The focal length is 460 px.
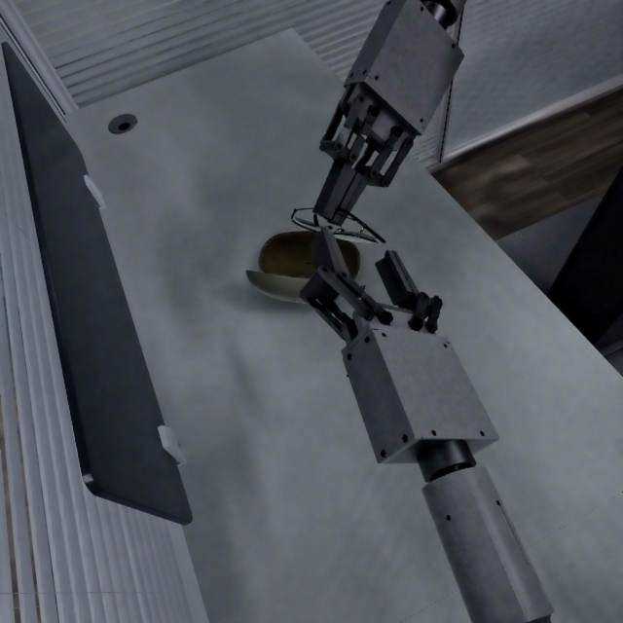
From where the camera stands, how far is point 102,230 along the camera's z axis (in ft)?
2.687

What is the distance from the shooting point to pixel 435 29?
0.450 meters

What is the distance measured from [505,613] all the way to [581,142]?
2.076 meters

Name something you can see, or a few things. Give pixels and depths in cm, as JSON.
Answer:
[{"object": "dark grey desk divider", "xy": [82, 259], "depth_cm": 61.2}, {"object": "thin metal framed glasses", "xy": [344, 233], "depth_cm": 43.2}]

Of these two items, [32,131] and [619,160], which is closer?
[32,131]

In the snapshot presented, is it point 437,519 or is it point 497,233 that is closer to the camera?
point 437,519

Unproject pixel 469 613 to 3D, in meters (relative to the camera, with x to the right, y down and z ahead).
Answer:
(0.092, 0.176, 0.265)

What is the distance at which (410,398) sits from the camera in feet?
1.015

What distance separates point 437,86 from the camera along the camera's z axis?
47.1cm

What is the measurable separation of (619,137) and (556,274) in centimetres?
118.1

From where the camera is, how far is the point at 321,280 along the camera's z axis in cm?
36.2

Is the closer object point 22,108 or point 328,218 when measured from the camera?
point 328,218

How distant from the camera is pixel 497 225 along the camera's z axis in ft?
5.561

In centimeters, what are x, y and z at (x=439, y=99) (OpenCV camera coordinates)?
(13.4, -22.2, 47.7)

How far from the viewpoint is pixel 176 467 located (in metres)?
0.592

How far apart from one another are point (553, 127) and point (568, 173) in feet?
0.918

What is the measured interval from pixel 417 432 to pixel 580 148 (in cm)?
199.7

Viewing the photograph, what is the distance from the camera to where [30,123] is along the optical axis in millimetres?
677
